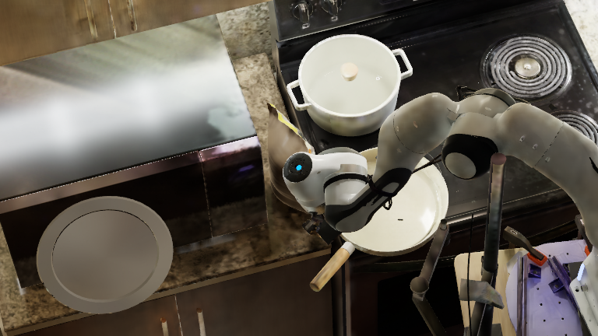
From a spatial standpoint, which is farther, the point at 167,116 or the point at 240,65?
the point at 240,65

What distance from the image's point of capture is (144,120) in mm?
4252

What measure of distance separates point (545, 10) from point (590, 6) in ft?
0.50

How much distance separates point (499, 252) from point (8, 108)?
117.5 cm

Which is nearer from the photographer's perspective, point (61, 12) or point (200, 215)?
point (61, 12)

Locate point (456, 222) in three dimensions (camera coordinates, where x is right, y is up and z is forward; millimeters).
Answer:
(374, -130, 4398)

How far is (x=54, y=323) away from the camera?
444.6 centimetres

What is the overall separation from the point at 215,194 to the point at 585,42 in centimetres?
110.7

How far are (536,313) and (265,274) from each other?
81.7cm

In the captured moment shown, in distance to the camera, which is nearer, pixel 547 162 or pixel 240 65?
pixel 547 162

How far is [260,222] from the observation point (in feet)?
14.64

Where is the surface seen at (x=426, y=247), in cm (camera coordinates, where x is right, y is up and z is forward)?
(30.5, -19.1, 444.8)

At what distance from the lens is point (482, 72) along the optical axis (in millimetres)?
4644

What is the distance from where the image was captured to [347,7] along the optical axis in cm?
453.4

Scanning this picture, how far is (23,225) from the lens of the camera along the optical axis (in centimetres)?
418.5

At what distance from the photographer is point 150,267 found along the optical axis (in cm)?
255.7

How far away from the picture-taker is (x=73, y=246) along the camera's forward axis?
8.483 feet
